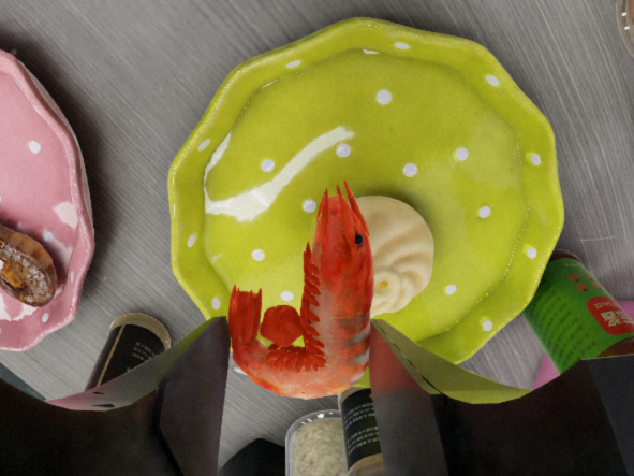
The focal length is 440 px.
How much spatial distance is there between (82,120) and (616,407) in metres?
0.226

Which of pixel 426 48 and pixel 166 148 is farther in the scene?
pixel 166 148

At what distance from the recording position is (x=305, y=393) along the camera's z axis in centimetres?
14.6

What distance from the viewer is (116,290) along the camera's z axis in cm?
23.5

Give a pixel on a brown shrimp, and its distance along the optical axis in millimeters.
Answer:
[25,254], 192 millimeters

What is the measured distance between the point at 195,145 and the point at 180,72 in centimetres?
4.1

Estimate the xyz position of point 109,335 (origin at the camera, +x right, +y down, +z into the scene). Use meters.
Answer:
(-0.119, 0.053, 0.227)

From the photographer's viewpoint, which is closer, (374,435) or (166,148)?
(166,148)

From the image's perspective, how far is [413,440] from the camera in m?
0.086

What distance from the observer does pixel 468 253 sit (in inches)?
8.98

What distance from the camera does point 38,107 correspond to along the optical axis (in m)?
0.161

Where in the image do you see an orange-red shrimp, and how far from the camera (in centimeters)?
(345,289), 12.7 centimeters

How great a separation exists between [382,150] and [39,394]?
1.007 feet

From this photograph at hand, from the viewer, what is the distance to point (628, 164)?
0.706ft

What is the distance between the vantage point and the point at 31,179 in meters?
0.191

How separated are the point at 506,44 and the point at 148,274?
0.223 meters

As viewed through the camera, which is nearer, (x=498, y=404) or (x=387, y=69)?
(x=498, y=404)

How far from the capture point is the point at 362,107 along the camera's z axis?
0.625ft

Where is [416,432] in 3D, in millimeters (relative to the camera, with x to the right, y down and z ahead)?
(21, 40, 83)
